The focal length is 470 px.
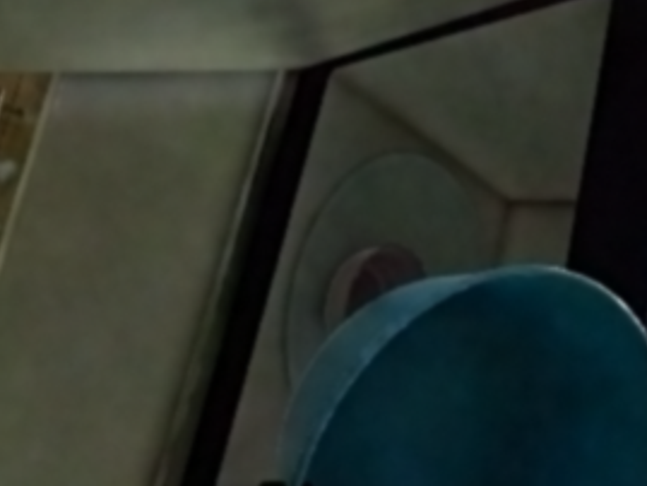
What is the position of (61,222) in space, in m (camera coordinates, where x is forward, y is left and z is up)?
(0.312, 0.195, 0.015)

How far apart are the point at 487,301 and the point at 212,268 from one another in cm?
29.5

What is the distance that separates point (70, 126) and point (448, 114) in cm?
32.7

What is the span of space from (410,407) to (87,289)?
271 mm

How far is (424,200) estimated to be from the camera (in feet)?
1.681

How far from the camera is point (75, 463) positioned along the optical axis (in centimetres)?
33.7

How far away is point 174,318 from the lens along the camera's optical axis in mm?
385

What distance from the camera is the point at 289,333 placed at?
0.386 m

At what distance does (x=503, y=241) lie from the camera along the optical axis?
64.1cm

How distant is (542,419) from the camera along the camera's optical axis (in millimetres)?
173

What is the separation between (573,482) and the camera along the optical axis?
6.53 inches

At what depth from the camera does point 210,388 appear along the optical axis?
38.9 centimetres

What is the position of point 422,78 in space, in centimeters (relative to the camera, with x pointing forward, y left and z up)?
(39.3, -7.3, 13.8)

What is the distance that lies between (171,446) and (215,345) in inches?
3.44

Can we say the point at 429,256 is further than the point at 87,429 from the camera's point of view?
Yes

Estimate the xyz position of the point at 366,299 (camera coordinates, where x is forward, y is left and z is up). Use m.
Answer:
(0.446, -0.030, -0.051)

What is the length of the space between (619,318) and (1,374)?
1.132 feet

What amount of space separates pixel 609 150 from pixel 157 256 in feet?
1.005

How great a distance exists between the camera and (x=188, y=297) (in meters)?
0.393
